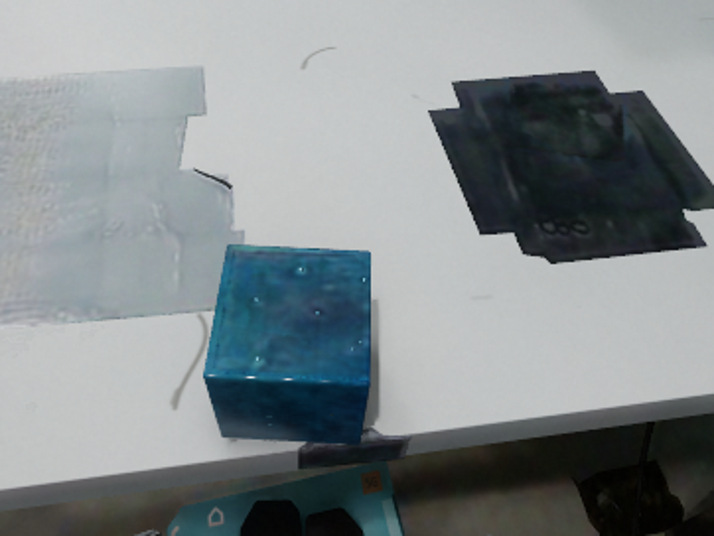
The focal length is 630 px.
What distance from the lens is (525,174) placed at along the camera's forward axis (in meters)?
0.365

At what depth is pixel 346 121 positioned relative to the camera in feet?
1.259

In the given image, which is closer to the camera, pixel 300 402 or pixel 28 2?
pixel 300 402

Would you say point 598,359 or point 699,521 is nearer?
point 598,359

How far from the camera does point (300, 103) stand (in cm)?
39.1

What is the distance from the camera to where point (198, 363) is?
11.28 inches

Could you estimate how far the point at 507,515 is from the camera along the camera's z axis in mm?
1002

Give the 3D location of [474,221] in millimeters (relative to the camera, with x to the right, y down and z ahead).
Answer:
(63, -26, 343)

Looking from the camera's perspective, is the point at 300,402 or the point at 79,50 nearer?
the point at 300,402

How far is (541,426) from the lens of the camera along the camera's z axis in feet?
0.963

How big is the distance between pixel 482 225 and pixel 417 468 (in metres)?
0.770

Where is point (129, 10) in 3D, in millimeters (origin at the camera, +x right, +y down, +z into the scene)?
(-165, -186, 439)

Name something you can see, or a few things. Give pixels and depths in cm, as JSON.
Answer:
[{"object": "blue cube", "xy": [290, 387], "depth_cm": 22.5}]

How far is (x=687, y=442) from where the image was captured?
3.566 feet

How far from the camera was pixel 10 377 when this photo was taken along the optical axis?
277 mm

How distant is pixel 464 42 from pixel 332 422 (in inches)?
11.76

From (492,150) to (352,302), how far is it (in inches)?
6.99

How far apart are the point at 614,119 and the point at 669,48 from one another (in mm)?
97
